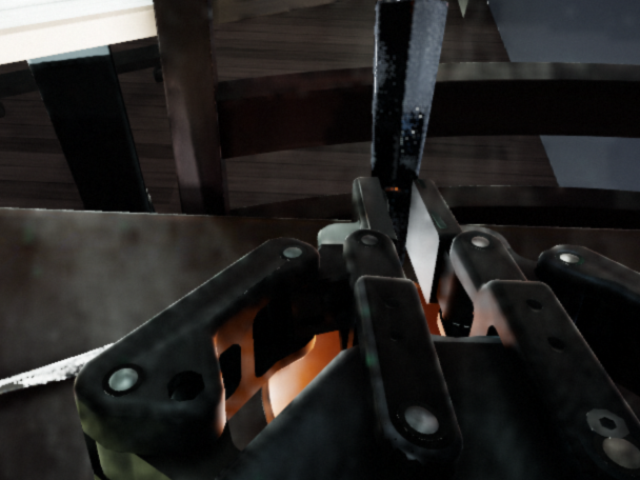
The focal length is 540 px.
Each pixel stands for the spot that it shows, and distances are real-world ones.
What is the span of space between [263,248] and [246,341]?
23mm

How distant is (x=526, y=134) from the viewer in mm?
352

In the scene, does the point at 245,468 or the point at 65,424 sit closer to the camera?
the point at 245,468

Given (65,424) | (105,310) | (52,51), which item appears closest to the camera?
(65,424)

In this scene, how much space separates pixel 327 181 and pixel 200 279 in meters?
1.152

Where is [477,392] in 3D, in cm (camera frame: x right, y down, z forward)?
(2.5, 2.5, 8.9)

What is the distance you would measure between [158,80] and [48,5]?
1315mm

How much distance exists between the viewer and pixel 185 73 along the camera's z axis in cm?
29.0

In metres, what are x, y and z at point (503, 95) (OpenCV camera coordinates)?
(0.113, -0.090, 0.335)

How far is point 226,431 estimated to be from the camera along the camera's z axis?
3.44 inches

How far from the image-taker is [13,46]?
0.422 meters

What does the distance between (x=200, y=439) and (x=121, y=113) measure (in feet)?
1.802

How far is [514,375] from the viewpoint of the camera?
0.093 metres

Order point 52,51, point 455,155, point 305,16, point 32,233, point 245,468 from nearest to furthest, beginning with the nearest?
point 245,468 → point 32,233 → point 52,51 → point 455,155 → point 305,16

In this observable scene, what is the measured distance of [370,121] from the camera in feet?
1.096

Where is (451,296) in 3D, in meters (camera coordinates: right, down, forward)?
(0.032, 0.014, 0.132)

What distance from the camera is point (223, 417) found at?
0.282 feet

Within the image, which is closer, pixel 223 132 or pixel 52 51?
pixel 223 132

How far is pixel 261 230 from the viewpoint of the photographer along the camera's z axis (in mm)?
313

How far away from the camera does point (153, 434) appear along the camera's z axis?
0.080m

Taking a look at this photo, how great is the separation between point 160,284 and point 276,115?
11.9cm

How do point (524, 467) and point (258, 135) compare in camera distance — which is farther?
point (258, 135)
